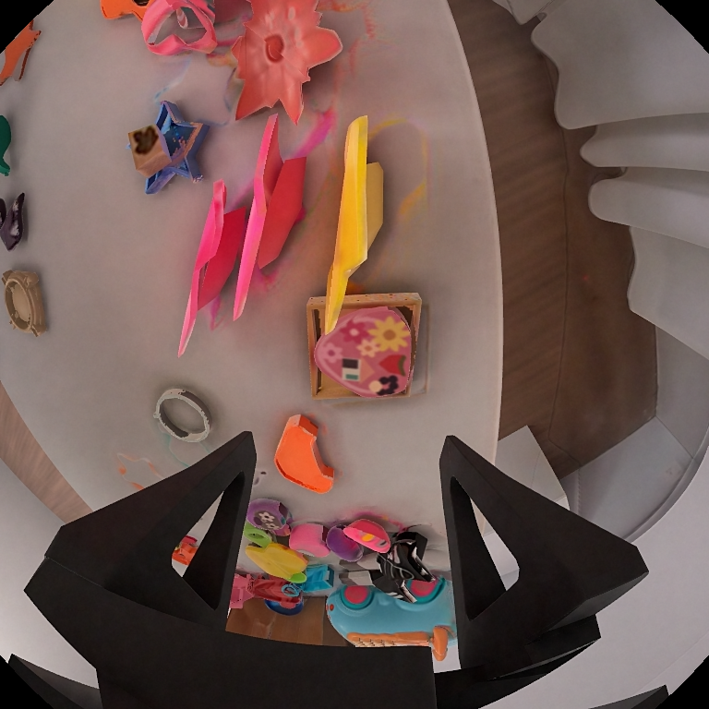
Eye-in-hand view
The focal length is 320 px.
- What is the direct line distance between pixel [524, 487] and the pink floral toy at [378, 366]? Measure in mm. Number only.
= 101
- How far does the pink floral toy at [378, 366] lie from the point of view of this shot? Measure in mm. Number only.
= 159
- Is the distance from the camera to pixel [456, 585] greater than the distance to pixel [388, 620]?
= nope
- Estimate how far from the lens pixel [215, 599] is. Measure in mm. Number only.
= 71
- Work out how far pixel [211, 290] is from the camera's viewpoint. Measure in mm. Number only.
= 145
- what is distance of pixel [524, 487] to the camera
Measure in mm. Number only.
= 66
- What is the depth value of pixel [285, 510]? Measure in mm. Number only.
= 242
